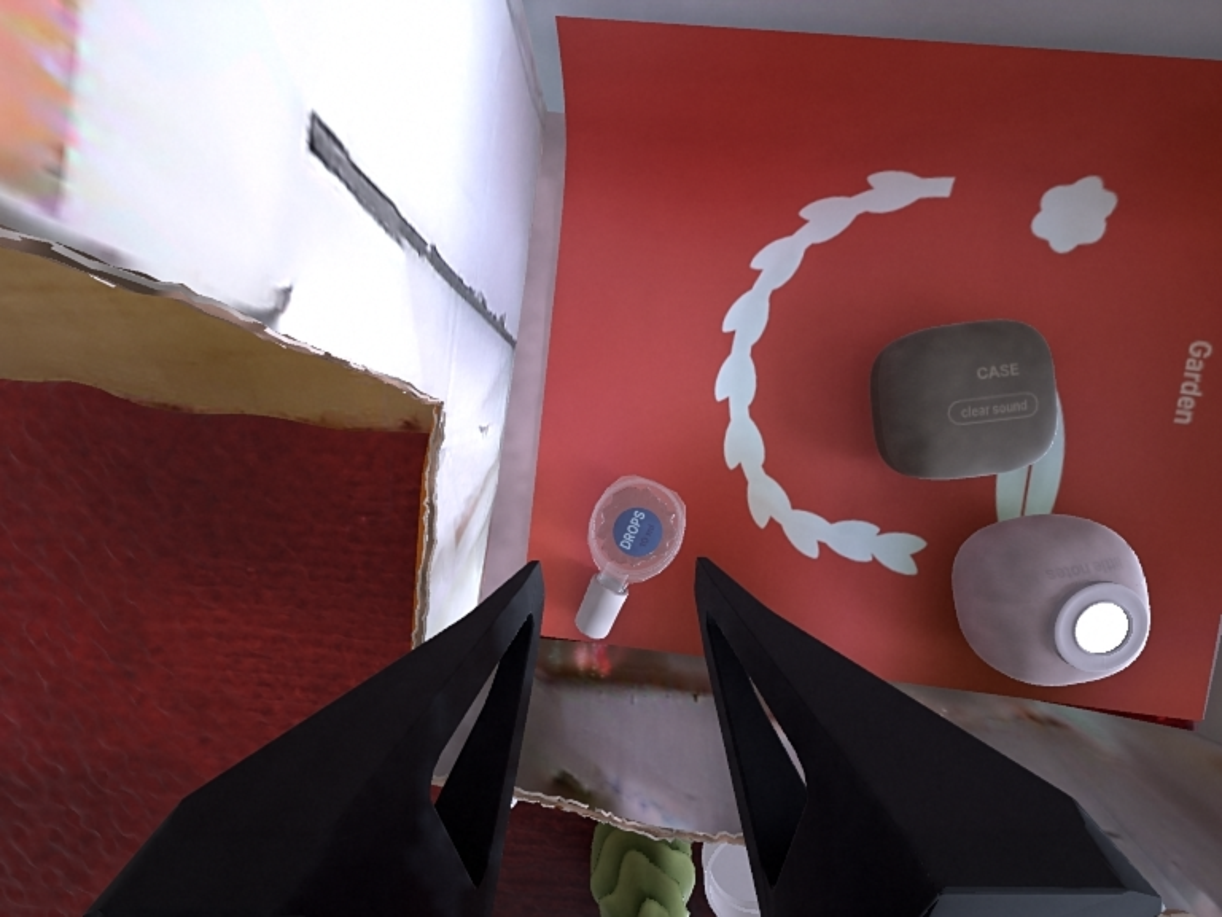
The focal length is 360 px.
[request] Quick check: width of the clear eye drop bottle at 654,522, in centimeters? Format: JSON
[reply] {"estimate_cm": 3.2}
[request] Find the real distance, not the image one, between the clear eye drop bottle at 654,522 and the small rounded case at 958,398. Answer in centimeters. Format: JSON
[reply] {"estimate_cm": 10.0}
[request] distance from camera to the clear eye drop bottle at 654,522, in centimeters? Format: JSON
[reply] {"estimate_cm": 12.2}
